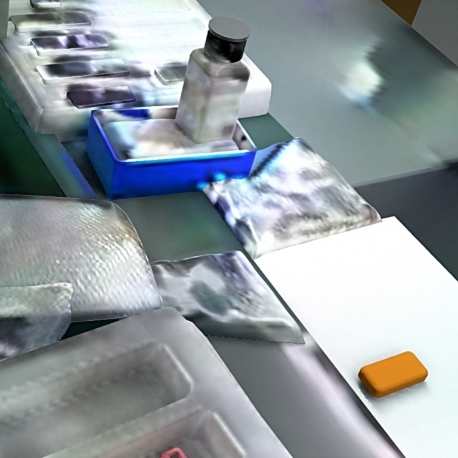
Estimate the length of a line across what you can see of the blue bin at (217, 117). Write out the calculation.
Real span: about 14.2 cm
Opposite edges: (90, 116), (242, 100)
Span in pixels = sqrt((242 - 90)^2 + (116 - 100)^2) = 153 px
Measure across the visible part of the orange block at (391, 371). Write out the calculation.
Real span: about 2.7 cm
Opposite edges: (387, 358), (399, 390)
Span in pixels = sqrt((399 - 387)^2 + (390 - 358)^2) = 34 px
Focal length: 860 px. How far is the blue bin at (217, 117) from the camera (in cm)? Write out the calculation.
Depth = focal length * real span / span in pixels = 860 * 14.2 / 153 = 79.8 cm
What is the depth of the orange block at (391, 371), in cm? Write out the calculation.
Depth = focal length * real span / span in pixels = 860 * 2.7 / 34 = 68.3 cm
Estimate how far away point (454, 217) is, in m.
1.261
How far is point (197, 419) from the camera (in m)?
0.558
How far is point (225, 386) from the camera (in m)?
0.572
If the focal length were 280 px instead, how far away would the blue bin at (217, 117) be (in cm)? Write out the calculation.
Depth = focal length * real span / span in pixels = 280 * 14.2 / 153 = 26.0 cm
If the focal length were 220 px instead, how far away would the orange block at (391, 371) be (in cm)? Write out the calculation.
Depth = focal length * real span / span in pixels = 220 * 2.7 / 34 = 17.5 cm
